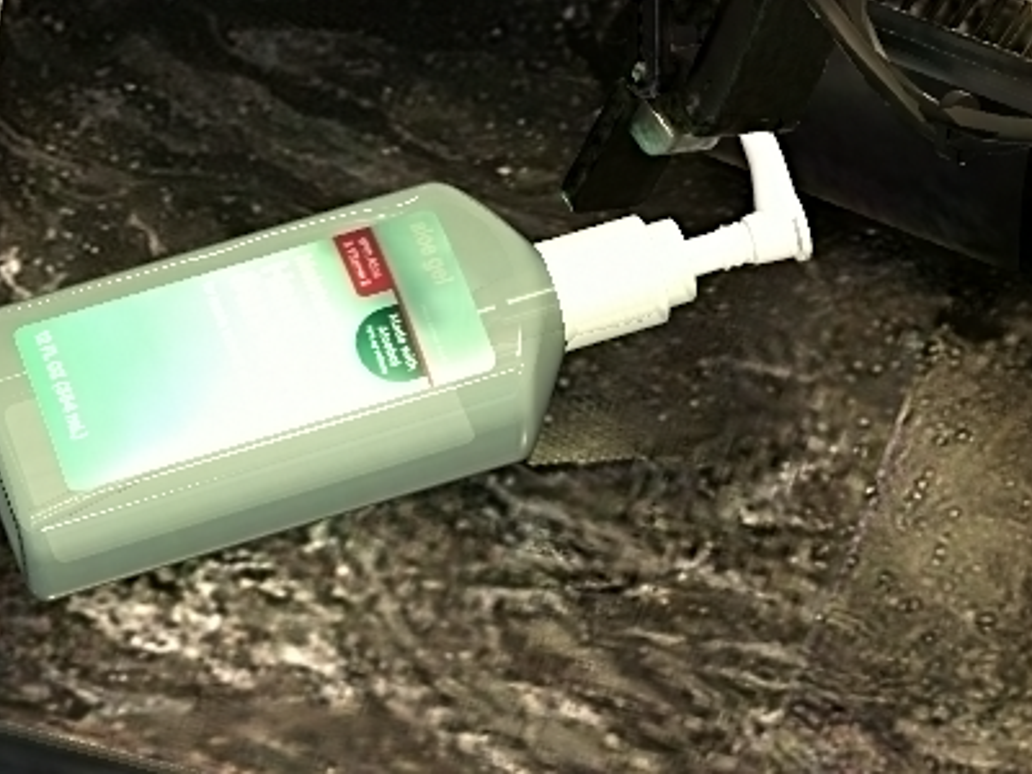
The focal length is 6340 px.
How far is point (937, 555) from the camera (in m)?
1.518
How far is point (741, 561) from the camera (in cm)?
152.2
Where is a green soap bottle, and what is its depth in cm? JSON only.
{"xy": [310, 331], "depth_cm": 152.3}
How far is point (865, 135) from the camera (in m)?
1.560
